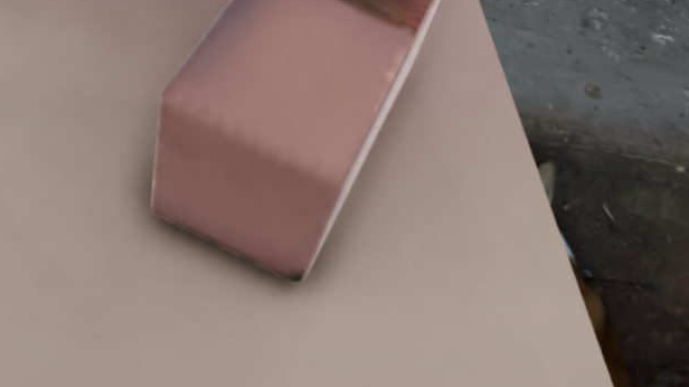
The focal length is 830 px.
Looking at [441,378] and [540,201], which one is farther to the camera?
[540,201]

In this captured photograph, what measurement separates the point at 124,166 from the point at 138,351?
0.054 m

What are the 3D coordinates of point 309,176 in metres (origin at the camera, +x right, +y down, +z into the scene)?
(-0.008, -0.004, 0.180)

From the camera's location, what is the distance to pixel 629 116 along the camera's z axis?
144.0 centimetres

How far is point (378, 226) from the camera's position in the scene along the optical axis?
0.769ft

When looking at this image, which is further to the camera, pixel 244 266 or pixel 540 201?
pixel 540 201

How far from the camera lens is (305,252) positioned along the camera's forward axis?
0.203m

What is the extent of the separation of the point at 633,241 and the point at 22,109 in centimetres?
126.8

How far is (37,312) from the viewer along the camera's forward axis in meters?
0.197

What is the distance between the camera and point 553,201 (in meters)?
1.365

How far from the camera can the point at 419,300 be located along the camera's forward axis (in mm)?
224

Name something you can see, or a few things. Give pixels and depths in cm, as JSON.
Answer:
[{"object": "pinkish block", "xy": [288, 46], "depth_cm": 19.5}]

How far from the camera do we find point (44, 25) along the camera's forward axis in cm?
24.7

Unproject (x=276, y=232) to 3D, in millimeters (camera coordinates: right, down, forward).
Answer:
(-16, 9, 201)

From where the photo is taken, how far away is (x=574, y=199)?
1.370m

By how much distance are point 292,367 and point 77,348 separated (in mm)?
51

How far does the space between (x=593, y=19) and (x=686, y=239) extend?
46.1 centimetres

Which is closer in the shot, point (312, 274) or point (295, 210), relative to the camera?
point (295, 210)
